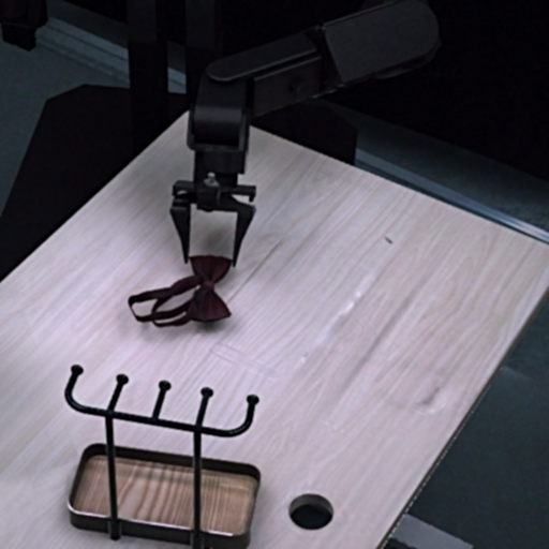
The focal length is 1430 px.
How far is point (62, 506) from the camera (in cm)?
157.0
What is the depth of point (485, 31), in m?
2.70
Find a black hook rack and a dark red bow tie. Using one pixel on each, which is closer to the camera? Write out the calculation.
Black hook rack: pixel (117, 500), depth: about 156.8 cm
Dark red bow tie: pixel (205, 305), depth: about 176.2 cm
Depths: 156.8 < 176.2
Closer: black hook rack
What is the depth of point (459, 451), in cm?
248.9
